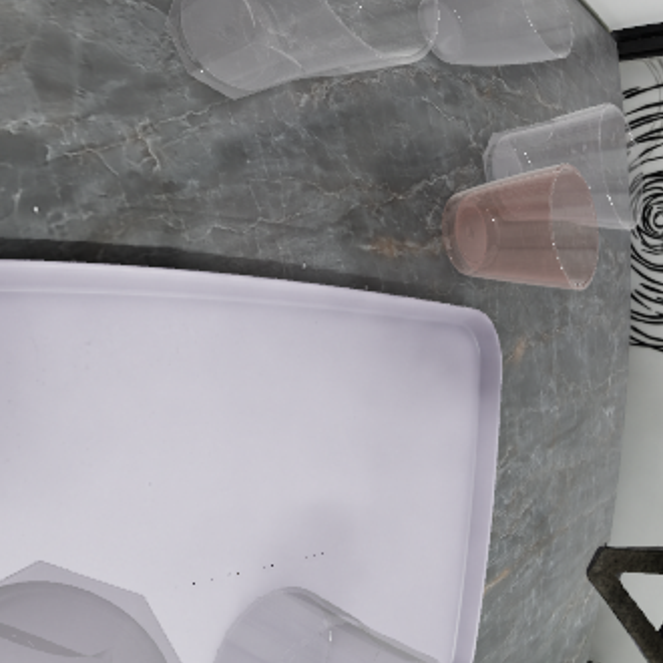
i need the depth for the point at (x=659, y=455)
0.703 metres.

Not the pixel distance, the real one: how far is the point at (x=535, y=493) from the red glass at (x=477, y=222)?
0.239 metres.

How much further from the lens than the point at (x=378, y=396) is the point at (x=535, y=493)?
0.152 metres.

Compute the depth of the red glass at (x=477, y=222) in camera coordinates.
0.399 metres.

Tell me the distance from the viewpoint to the point at (x=434, y=344).
0.410 metres.

Distance, the point at (x=597, y=378) to the point at (x=434, y=344)?
0.278 metres.

Ranking the point at (x=418, y=541) and the point at (x=597, y=378) by distance from the camera, which comes out farther?
The point at (x=597, y=378).

How far does the camera sit from the point at (x=99, y=125)?
0.257 metres.

